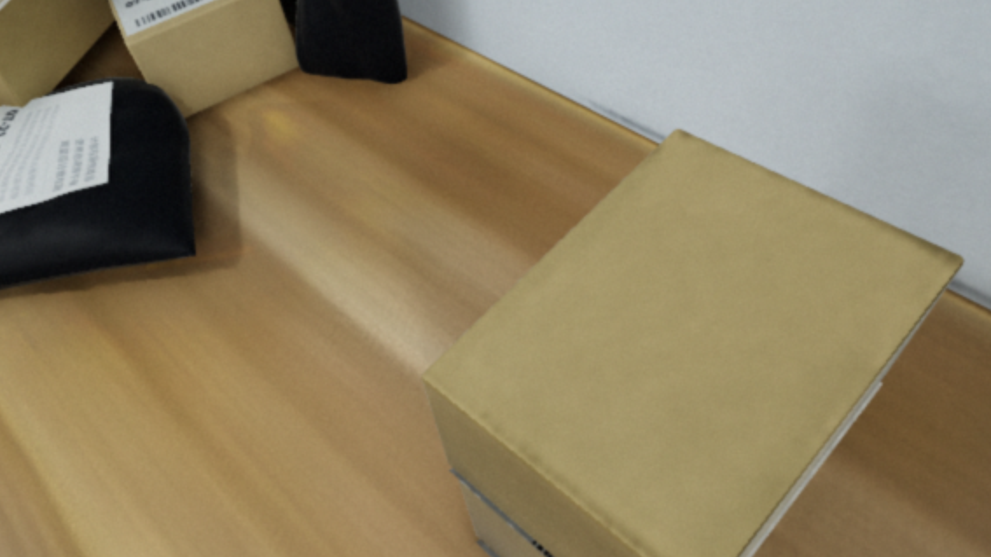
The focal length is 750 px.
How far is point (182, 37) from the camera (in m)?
0.492
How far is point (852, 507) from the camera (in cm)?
30.7
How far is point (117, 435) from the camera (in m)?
0.392
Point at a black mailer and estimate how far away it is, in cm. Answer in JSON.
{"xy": [58, 173], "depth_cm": 45.2}
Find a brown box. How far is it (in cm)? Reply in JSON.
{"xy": [609, 343], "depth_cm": 21.2}
